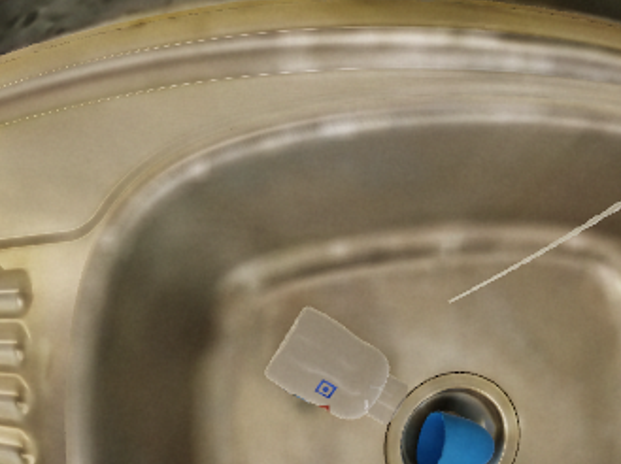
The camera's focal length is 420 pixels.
Seen from the camera, the clear plastic bottle at pixel (340, 376) lies at a depth of 10.0 inches.
The clear plastic bottle at pixel (340, 376) has a width of 2.0 inches.
